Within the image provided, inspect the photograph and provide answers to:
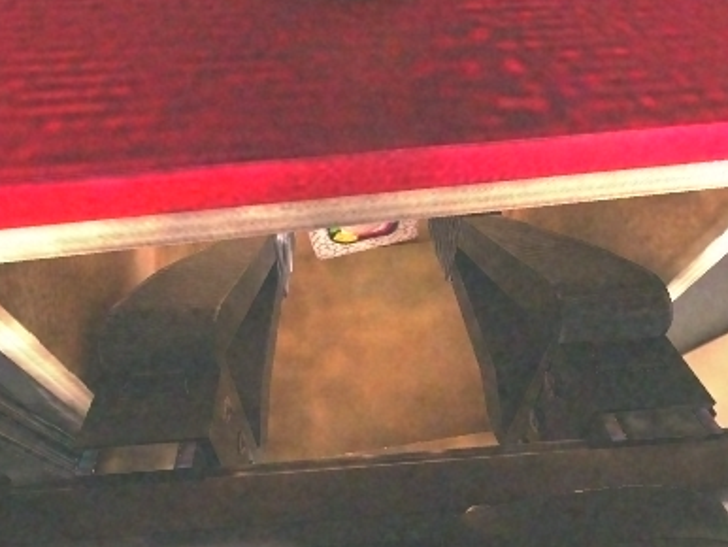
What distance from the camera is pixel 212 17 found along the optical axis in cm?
5.9

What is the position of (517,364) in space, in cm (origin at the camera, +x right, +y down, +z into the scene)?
(3.7, 2.2, 11.1)

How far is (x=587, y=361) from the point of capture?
0.253 ft

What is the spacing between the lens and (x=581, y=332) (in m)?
0.079

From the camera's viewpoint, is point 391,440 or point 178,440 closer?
point 178,440

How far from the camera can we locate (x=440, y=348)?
0.169m

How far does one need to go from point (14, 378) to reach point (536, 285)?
0.302 metres

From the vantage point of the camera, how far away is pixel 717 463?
65 millimetres

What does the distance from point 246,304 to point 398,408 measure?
0.081 meters

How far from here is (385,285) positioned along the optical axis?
7.26 inches

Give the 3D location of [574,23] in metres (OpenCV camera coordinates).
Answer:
(0.029, -0.035, 0.063)

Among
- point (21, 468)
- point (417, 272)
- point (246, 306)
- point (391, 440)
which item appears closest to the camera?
point (246, 306)

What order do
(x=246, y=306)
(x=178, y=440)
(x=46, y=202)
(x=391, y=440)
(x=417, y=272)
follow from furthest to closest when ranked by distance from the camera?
(x=417, y=272), (x=391, y=440), (x=246, y=306), (x=178, y=440), (x=46, y=202)

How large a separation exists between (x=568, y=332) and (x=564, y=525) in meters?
0.036

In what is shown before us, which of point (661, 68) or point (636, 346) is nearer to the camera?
point (661, 68)

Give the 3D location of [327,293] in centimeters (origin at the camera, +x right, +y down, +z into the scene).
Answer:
(-1.5, 0.8, 18.1)

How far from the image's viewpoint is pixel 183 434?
68 millimetres

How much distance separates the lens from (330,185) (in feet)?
0.155

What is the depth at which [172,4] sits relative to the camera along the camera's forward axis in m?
0.061

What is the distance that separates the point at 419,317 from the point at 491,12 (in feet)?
0.408

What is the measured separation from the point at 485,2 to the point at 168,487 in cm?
8.4

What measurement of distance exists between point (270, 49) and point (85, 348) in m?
0.057

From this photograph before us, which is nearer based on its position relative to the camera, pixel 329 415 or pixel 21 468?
pixel 329 415
